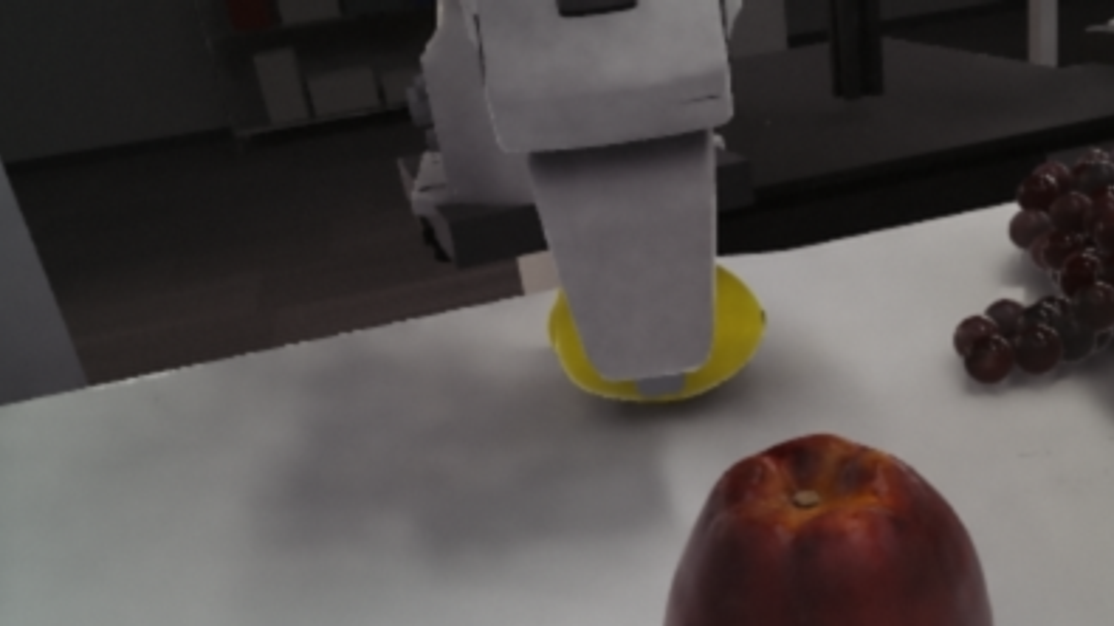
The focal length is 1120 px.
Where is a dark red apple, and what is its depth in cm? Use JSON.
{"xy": [796, 545], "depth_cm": 20.1}
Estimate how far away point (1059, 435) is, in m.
0.39
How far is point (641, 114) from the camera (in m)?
0.29
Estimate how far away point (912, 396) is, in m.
0.43
